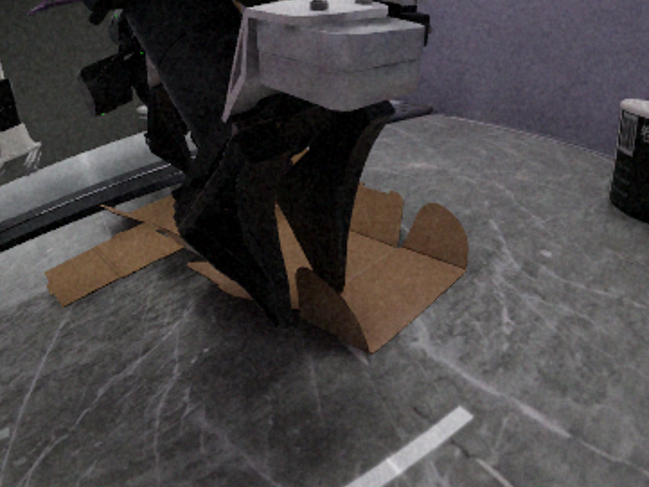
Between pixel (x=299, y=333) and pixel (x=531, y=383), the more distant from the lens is pixel (x=299, y=333).
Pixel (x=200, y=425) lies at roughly 193 mm from the camera.
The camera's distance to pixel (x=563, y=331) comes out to 223 mm.
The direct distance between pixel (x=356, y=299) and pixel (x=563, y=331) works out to 134 mm.
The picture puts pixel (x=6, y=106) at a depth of 1004 mm.
